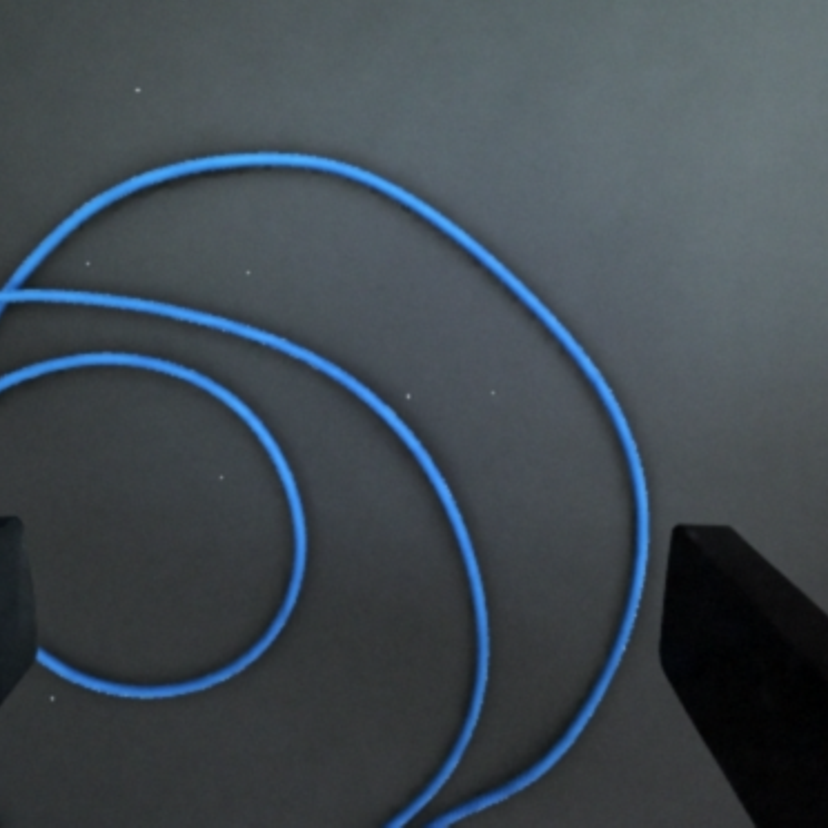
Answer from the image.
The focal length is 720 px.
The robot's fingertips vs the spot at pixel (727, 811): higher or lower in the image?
higher
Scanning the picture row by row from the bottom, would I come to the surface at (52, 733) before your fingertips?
yes
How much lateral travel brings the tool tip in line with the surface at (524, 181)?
right by 7.6 centimeters
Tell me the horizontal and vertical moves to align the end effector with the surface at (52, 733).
left by 19.6 centimeters / down by 25.7 centimeters
